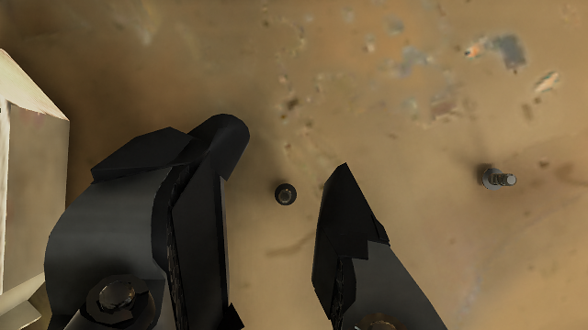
From the end effector fingertips to the spot at 8,93 it is 7 centimetres.
The lateral offset of the spot at 37,153 from the gripper fingertips is 6 centimetres left.
From the fingertips, the distance to the spot at 43,165 comes to 6 centimetres.
Measured from the camera, the spot at 37,153 is 13 centimetres away.
